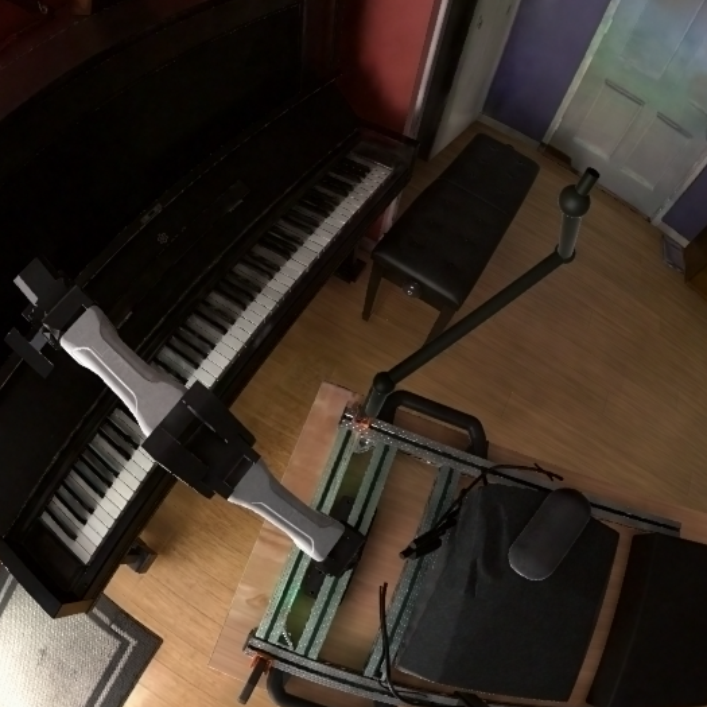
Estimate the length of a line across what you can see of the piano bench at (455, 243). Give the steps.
Actual size ≈ 34.4 cm
Edges: (404, 211), (487, 263)
Size in the image = √((487 - 404)² + (263 - 211)²) = 98 px
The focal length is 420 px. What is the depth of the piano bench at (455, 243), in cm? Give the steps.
Distance = focal length · actual size / size in the image = 420 · 34.4 / 98 = 147.4 cm
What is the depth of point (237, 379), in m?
0.844
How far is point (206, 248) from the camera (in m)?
0.841
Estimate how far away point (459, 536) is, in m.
0.572
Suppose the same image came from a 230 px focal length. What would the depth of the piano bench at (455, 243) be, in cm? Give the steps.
Distance = focal length · actual size / size in the image = 230 · 34.4 / 98 = 80.7 cm
